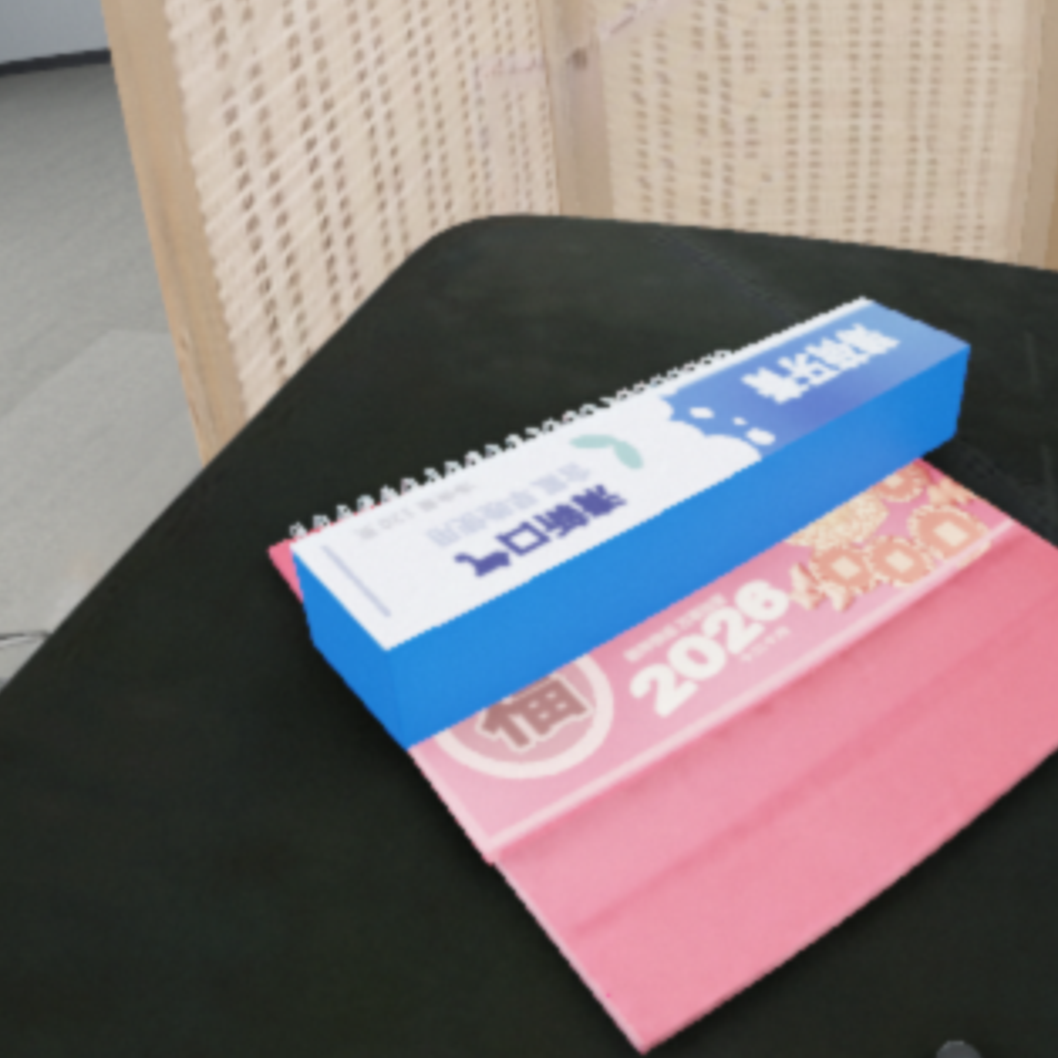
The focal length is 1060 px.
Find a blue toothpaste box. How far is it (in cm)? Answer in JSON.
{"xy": [453, 601], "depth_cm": 25.7}
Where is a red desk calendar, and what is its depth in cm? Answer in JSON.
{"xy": [803, 692], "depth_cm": 26.9}
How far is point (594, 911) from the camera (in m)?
0.227
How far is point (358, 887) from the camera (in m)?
0.247
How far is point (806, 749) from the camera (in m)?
0.253
